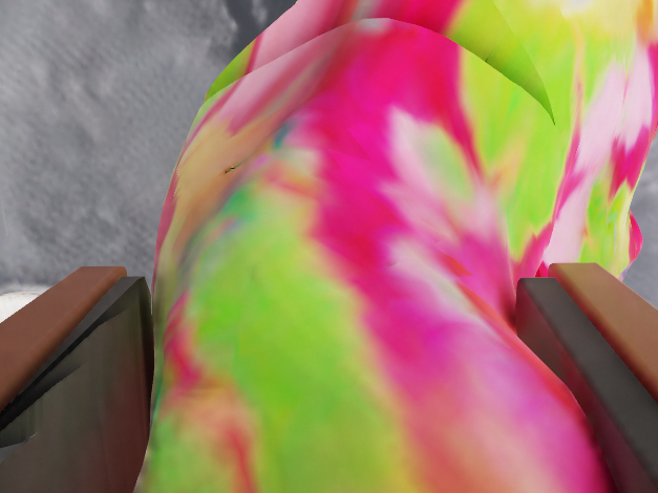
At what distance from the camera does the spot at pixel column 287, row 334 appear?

1.8 in.

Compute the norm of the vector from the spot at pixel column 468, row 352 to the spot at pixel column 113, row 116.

7.2 in.

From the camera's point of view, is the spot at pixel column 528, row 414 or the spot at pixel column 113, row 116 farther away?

The spot at pixel column 113, row 116.

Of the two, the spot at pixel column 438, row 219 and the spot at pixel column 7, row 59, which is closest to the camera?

The spot at pixel column 438, row 219.

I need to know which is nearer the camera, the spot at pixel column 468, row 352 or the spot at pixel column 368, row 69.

The spot at pixel column 468, row 352.

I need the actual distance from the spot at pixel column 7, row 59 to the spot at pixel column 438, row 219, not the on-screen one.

6.8 in.

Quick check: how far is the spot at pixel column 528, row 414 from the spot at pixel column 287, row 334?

0.6 in.

